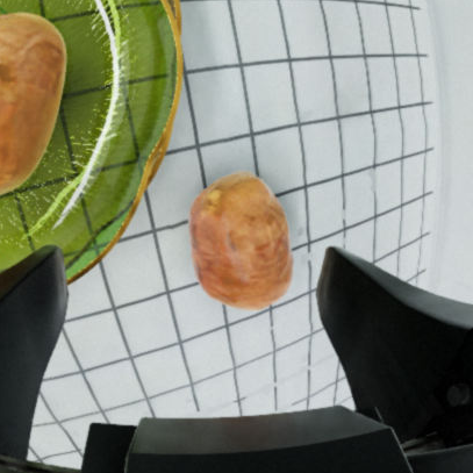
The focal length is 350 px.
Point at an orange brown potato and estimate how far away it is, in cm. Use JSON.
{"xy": [227, 253], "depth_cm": 18.9}
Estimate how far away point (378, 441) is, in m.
0.020
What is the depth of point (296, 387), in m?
0.316
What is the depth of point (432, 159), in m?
0.302
